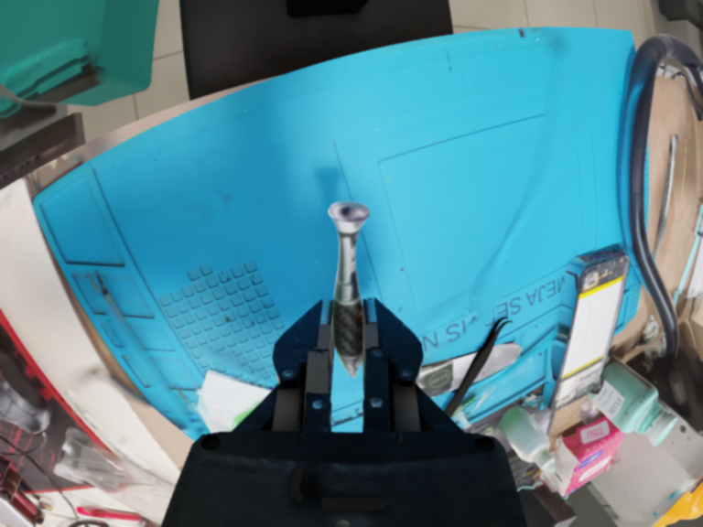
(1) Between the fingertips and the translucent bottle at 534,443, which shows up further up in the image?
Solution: The fingertips are further up in the image.
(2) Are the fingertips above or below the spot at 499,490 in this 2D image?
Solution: In the 2D image, the fingertips are above the spot at 499,490.
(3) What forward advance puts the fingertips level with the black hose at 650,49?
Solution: Estimated 8.8 centimetres.
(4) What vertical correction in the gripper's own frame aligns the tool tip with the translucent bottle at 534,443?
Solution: In the tool frame, the vertical correction needed to align with the translucent bottle at 534,443 is 15.1 centimetres down.
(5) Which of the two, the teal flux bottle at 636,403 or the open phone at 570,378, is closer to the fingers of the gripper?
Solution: It would be the open phone.
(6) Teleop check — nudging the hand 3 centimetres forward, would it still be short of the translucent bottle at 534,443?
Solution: nope
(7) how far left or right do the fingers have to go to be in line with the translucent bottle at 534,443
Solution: 16.3 centimetres right to line up with the translucent bottle at 534,443.
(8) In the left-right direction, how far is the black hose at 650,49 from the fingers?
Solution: 24.5 centimetres right, roughly.
